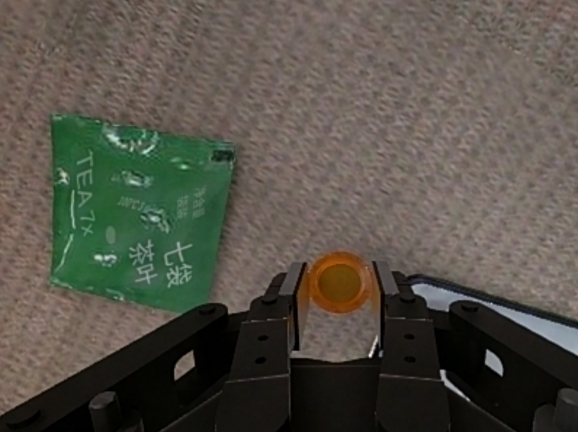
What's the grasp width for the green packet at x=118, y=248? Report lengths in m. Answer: roughly 0.090 m
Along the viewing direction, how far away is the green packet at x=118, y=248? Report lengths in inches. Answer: roughly 7.5 in
